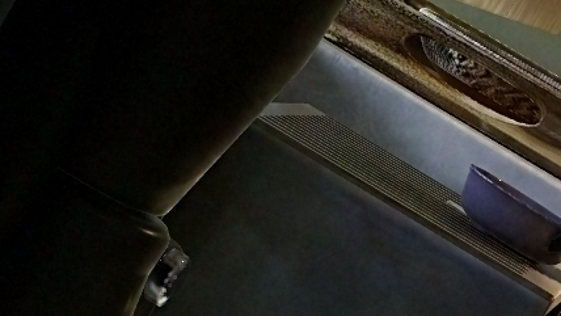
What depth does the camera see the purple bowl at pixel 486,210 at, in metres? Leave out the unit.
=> 2.56
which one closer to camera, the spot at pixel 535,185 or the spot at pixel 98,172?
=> spot at pixel 98,172
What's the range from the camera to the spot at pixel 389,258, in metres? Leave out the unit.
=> 2.44
